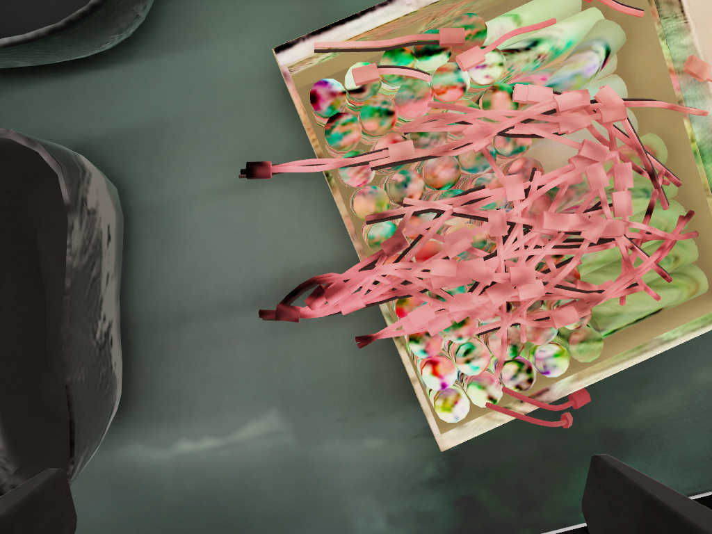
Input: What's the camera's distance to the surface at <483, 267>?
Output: Its depth is about 186 mm.
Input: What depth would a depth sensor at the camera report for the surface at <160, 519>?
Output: Somewhere near 274 mm.
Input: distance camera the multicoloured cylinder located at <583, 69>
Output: 211 mm, roughly.
